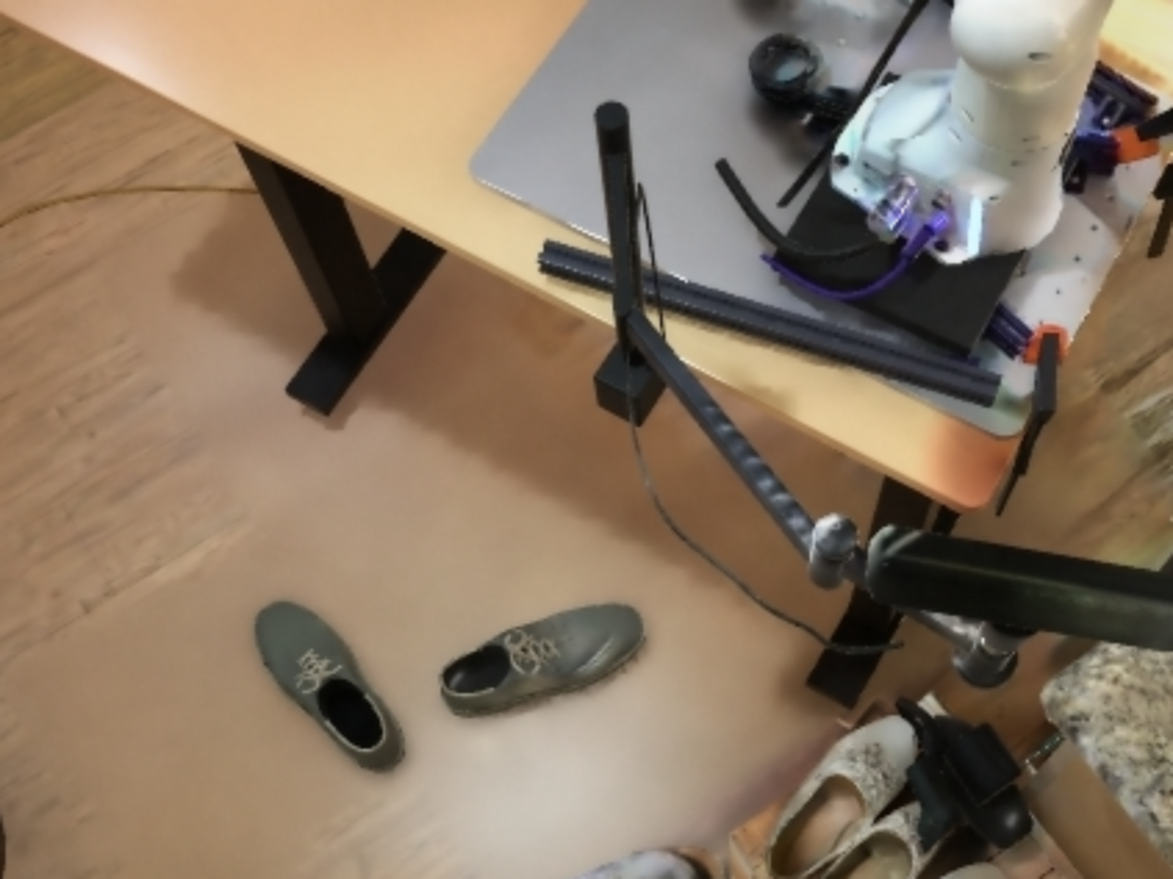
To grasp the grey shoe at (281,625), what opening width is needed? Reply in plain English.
The real-world width of the grey shoe at (281,625) is close to 0.11m.
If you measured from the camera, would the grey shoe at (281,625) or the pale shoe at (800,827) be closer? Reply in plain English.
Weighing the grey shoe at (281,625) against the pale shoe at (800,827) for camera distance, the nearer is the pale shoe.
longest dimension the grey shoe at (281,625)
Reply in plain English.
The real-world length of the grey shoe at (281,625) comes to approximately 0.30m.
